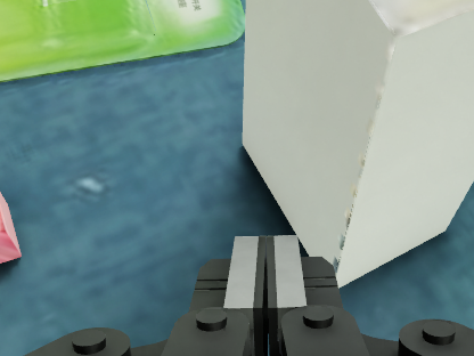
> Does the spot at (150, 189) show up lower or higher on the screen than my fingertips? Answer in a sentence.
The spot at (150, 189) is higher in the shot.
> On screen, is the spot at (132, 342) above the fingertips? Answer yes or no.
No.
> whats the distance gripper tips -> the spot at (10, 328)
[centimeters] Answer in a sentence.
The gap between the jaw tips and the spot at (10, 328) is about 26.9 cm.
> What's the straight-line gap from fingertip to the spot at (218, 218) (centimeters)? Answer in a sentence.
The gap from the gripper tips to the spot at (218, 218) is around 26.5 cm.
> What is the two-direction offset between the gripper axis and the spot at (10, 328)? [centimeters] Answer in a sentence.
The alignment correction needed for the spot at (10, 328) in the end effector's frame is 13.6 cm left and 11.6 cm down.
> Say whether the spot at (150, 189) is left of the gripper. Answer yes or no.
yes
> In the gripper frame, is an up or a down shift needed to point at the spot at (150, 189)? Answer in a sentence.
For pointing at the spot at (150, 189), the required vertical shift in the end effector's frame is down.
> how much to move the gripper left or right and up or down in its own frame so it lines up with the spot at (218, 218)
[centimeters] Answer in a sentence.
The in-plane displacement from the gripper axis to the spot at (218, 218) amounts to 3.0 cm left and 7.5 cm down.
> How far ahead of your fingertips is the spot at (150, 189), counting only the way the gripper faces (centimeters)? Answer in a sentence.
The along-axis distance from the fingertips to the spot at (150, 189) works out to 26.4 cm.
